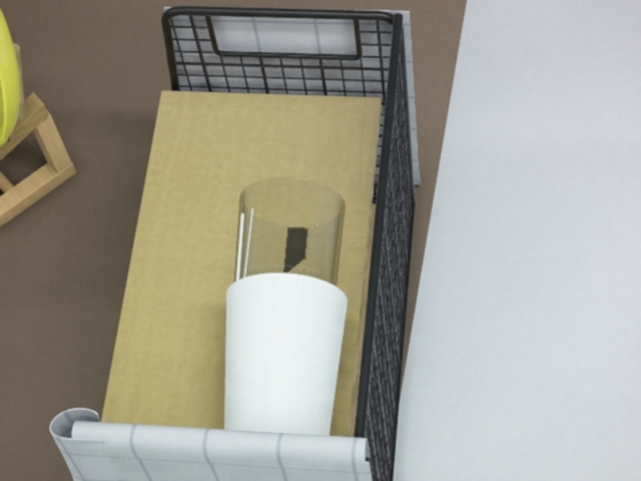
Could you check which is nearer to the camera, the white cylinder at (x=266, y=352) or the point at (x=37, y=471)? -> The white cylinder at (x=266, y=352).
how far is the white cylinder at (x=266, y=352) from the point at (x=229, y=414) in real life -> 4.1 cm.
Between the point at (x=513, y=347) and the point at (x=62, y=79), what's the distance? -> 43.3 cm.
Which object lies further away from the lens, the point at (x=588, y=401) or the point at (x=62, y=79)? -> The point at (x=62, y=79).
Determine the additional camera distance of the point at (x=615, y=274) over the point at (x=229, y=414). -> 24.4 cm.
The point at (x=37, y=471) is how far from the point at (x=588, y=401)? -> 38.9 cm.
